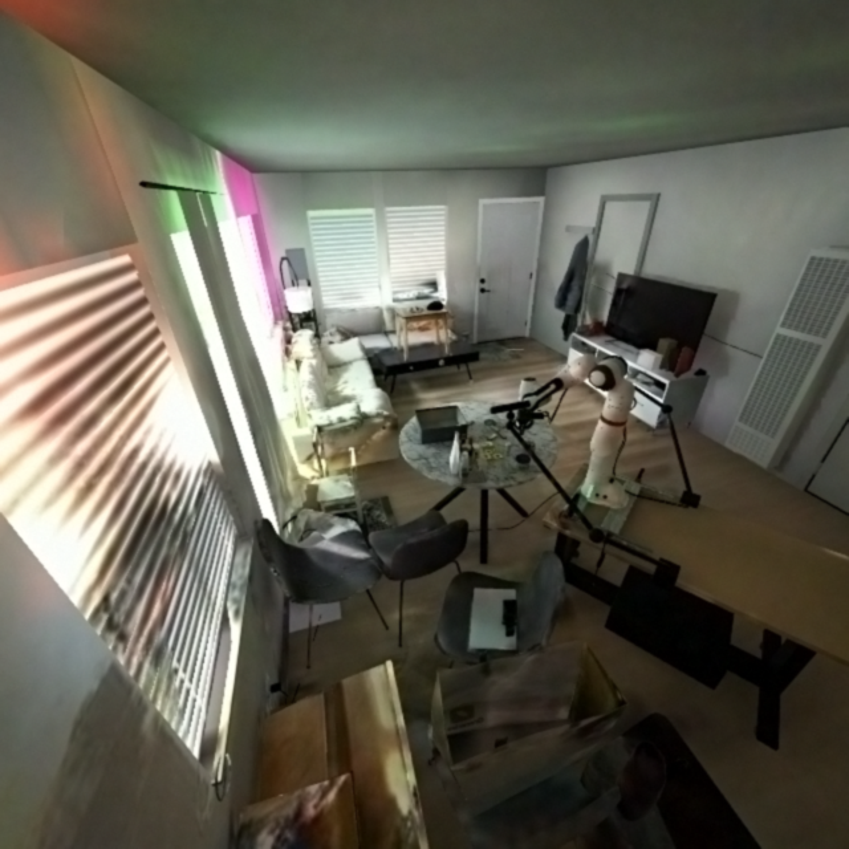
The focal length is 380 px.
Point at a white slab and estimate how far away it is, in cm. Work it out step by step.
Location: (486, 616)
Edges: (492, 648), (494, 589)
Span in pixels = sqrt((494 - 492)**2 + (648 - 589)**2) = 59 px
Physical span ~ 27.3 cm
Distance from the camera = focal length * physical span / span in pixels = 380 * 27.3 / 59 = 175.8 cm
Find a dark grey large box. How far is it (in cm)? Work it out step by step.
Location: (449, 417)
Edges: (416, 427), (466, 421)
Span in pixels = sqrt((466 - 416)**2 + (427 - 421)**2) = 50 px
Physical span ~ 34.4 cm
Distance from the camera = focal length * physical span / span in pixels = 380 * 34.4 / 50 = 261.4 cm
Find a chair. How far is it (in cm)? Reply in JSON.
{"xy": [418, 543], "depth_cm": 174.7}
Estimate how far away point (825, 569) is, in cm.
162.2
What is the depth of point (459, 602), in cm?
184.2
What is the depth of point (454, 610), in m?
1.809
